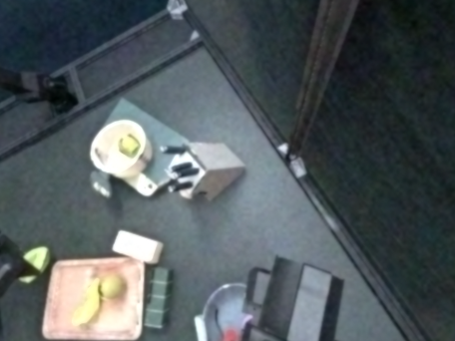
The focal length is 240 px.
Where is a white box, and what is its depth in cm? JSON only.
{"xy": [122, 244], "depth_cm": 49.0}
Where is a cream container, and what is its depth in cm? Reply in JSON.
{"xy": [129, 169], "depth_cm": 49.7}
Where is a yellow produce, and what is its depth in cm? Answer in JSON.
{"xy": [84, 313], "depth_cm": 46.2}
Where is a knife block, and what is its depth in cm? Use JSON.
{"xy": [221, 175], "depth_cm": 45.2}
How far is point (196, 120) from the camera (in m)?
0.595
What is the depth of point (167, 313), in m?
0.452
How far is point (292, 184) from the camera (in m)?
0.495
